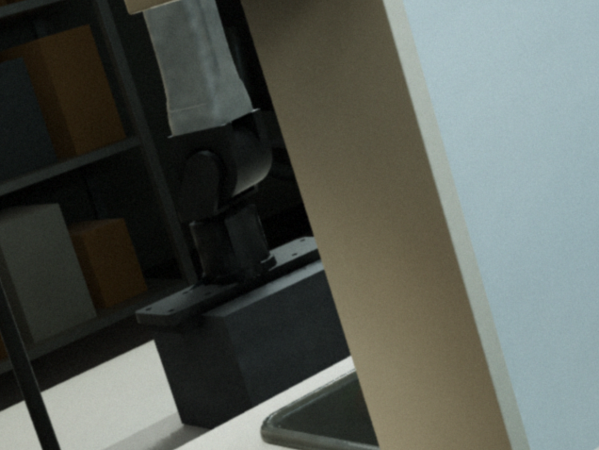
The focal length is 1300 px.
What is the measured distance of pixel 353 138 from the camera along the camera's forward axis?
0.558m

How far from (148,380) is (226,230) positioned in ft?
1.166

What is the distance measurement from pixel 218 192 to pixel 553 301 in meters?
0.570

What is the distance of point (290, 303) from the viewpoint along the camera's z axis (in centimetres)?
113.7

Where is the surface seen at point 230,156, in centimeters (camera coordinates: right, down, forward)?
(-6.0, -5.9, 111.9)

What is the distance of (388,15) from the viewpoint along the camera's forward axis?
51.4cm

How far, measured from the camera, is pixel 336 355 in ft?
3.821

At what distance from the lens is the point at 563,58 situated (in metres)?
0.603

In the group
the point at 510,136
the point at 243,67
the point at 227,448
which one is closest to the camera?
the point at 510,136

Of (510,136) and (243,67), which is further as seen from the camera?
(243,67)

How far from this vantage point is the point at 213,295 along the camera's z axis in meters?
1.133

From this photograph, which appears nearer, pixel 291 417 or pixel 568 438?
pixel 568 438

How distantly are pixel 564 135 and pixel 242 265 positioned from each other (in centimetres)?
58.8

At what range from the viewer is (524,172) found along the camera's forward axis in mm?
586

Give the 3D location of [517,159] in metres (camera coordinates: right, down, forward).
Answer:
(0.098, -0.029, 0.584)

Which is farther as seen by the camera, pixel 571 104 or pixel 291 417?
pixel 291 417

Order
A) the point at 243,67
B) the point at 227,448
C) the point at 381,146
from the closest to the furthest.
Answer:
the point at 381,146, the point at 227,448, the point at 243,67

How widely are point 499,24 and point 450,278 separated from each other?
12.1cm

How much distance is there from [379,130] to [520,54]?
8.8 centimetres

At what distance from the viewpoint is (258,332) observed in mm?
1117

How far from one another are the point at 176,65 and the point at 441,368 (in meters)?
0.617

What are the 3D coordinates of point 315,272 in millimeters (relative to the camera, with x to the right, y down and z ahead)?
(14, 42, 1158)

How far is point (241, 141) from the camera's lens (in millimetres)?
1141
